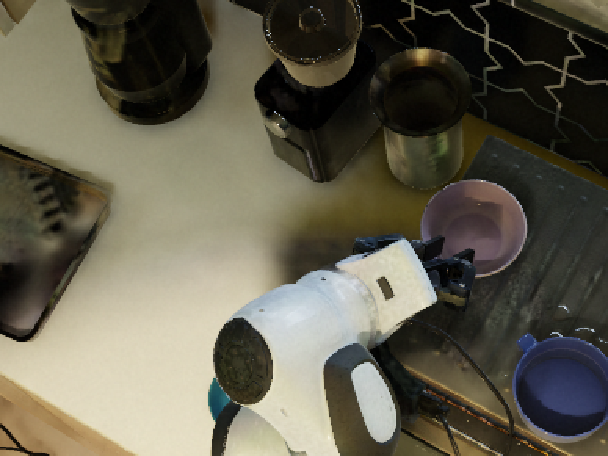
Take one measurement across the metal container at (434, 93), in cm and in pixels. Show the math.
Actual span ≈ 10.6 cm
Edge pixels: (378, 118), (462, 118)
Span in the image = 462 - 378 = 84 px
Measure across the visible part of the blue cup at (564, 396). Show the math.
Actual span ≈ 11.1 cm
Edge pixels: (561, 443), (569, 337)
Span in the image = √((569 - 561)² + (443 - 337)²) = 106 px
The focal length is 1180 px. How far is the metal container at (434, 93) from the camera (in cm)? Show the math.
Distance = focal length × actual span / span in the image = 1180 × 10.6 / 84 = 148.9 cm
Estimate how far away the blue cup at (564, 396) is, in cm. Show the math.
Distance = focal length × actual span / span in the image = 1180 × 11.1 / 106 = 123.6 cm
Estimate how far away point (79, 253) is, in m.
1.620
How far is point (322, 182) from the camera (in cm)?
165.1
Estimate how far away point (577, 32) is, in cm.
135.0
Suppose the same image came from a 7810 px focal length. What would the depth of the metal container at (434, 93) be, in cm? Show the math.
Distance = focal length × actual span / span in the image = 7810 × 10.6 / 84 = 985.5 cm
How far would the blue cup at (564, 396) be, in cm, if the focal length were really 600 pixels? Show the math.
Distance = focal length × actual span / span in the image = 600 × 11.1 / 106 = 62.8 cm
